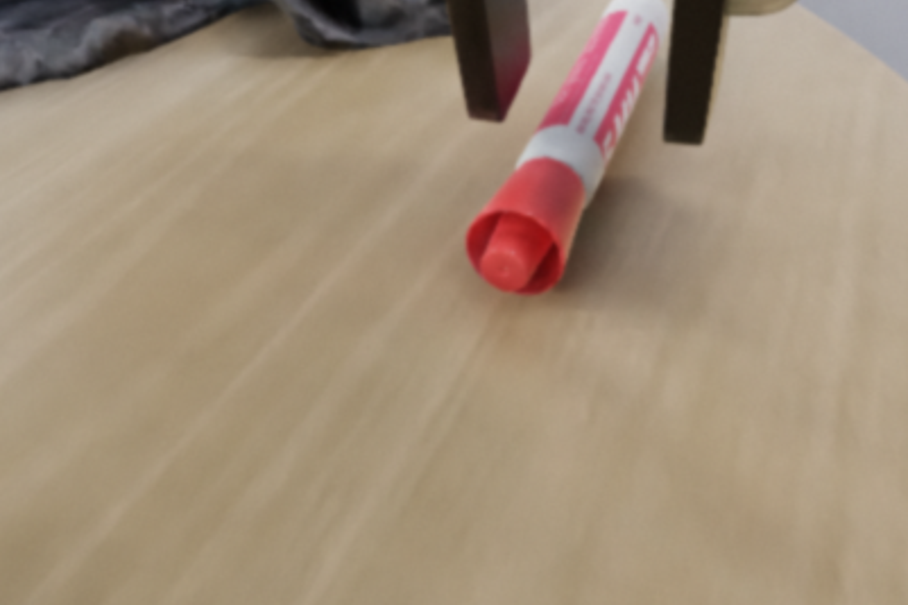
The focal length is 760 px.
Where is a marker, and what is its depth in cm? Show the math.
Location: (617, 60)
Endpoints: (570, 72), (633, 108)
Size in the image = √((633 - 570)² + (108 - 72)²) = 73 px
Actual size ≈ 1.7 cm
Depth = focal length · actual size / size in the image = 760 · 1.7 / 73 = 17.7 cm
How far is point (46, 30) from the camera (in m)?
0.229
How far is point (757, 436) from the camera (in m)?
0.113
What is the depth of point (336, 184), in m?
0.175
